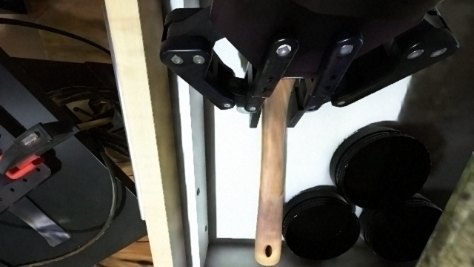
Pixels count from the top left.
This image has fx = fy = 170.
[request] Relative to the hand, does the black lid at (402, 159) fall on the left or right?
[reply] Right
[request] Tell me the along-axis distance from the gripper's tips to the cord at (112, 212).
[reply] 7.3 centimetres
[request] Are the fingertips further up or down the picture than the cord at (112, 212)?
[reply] Up
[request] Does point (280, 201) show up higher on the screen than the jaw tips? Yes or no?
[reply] No
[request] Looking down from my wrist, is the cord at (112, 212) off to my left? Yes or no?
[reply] Yes
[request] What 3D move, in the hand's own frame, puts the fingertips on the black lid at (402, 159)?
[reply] 16.6 centimetres right, 2.9 centimetres down, 5.3 centimetres forward
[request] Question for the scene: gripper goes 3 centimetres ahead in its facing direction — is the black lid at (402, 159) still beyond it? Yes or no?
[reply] Yes
